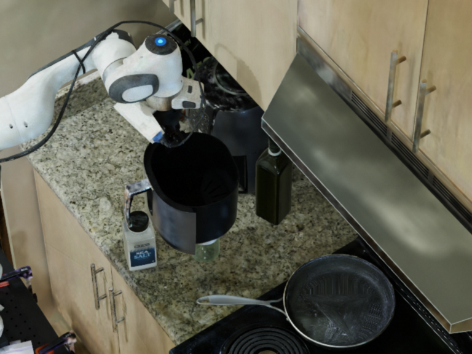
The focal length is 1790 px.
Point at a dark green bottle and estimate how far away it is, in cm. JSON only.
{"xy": [273, 184], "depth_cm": 447.4}
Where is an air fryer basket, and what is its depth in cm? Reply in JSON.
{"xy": [169, 217], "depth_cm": 403.9}
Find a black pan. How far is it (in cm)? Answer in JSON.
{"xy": [350, 305], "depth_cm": 437.5}
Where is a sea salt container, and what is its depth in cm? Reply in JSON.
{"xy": [142, 255], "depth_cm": 447.2}
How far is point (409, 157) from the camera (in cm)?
354.5
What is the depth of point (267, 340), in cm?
431.9
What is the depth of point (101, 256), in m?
4.742
